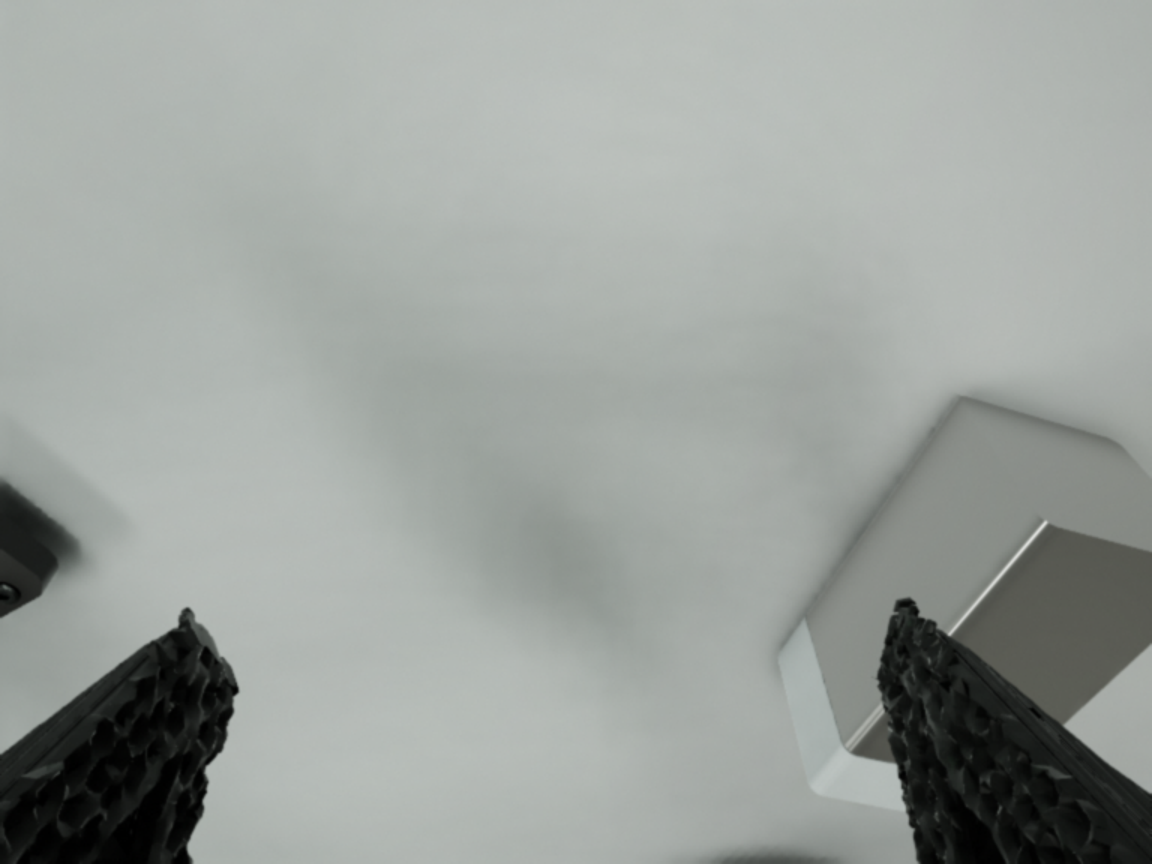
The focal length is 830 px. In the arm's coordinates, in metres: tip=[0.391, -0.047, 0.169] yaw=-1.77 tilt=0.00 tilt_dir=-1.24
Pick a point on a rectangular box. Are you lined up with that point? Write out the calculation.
Rectangular box: pixel (879, 785)
Spot straight below the gripper: (565, 250)
Offset right in the picture ≈ 0.101 m
Offset up in the picture ≈ -0.159 m
Picture right, in the arm's axes = (cos(yaw), sin(yaw)) = (cos(-1.77), sin(-1.77)) = (-0.198, -0.980)
Picture up, in the arm's axes = (-sin(yaw), cos(yaw)) = (0.980, -0.198)
Move = offset right × picture right + offset up × picture up = 0.101 × (-0.198, -0.980) + (-0.159) × (0.980, -0.198) = (-0.176, -0.067) m
Goal = tip + move = (0.391, -0.047) + (-0.176, -0.067) = (0.215, -0.114) m
Length of the move = √((-0.176)² + (-0.067)²) = 0.188 m
Lined up (within 0.02 m)? 0.188 ≥ 0.02, so no
